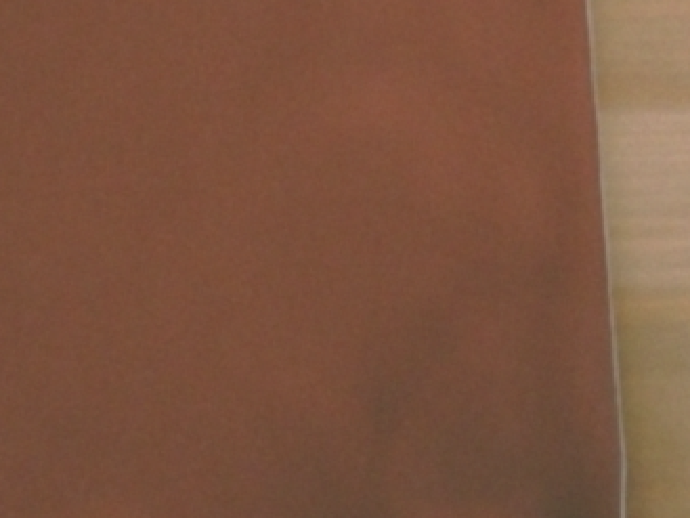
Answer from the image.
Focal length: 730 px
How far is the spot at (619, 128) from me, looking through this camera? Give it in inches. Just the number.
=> 6.3
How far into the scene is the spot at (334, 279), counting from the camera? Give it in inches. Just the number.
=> 6.5
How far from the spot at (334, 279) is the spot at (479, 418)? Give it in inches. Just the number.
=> 1.7
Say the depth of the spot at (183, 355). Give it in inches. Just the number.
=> 6.6
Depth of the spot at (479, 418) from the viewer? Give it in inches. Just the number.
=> 6.1
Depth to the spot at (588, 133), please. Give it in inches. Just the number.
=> 6.2
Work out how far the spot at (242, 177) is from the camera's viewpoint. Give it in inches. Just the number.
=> 6.5
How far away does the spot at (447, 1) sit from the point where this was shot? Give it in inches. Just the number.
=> 6.3
